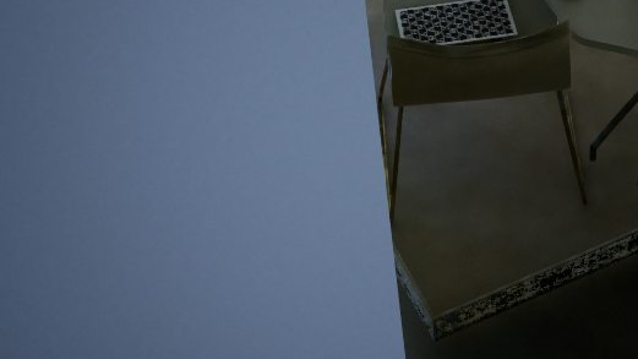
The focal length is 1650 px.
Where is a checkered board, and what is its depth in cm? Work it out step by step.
Location: (474, 23)
Endpoints: (399, 32), (511, 16)
Size in the image = √((511 - 399)² + (32 - 16)²) = 113 px
True size ≈ 29.8 cm
Depth = focal length × true size / size in the image = 1650 × 29.8 / 113 = 435.1 cm
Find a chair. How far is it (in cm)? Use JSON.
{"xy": [541, 71], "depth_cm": 413.0}
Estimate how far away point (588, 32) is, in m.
4.032
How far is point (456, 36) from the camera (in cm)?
430.7
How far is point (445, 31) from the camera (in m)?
4.331
